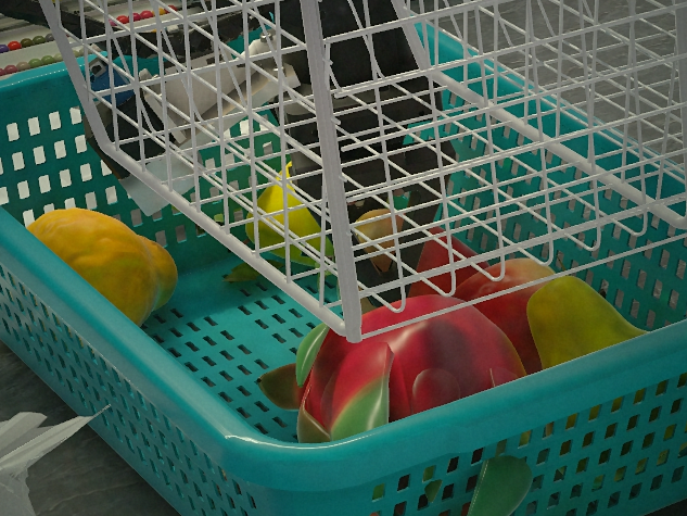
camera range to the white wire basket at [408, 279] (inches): 22.8
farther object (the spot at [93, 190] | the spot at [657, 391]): spot at [93, 190]
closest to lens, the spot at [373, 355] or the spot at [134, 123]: spot at [134, 123]
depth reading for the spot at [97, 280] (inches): 41.4
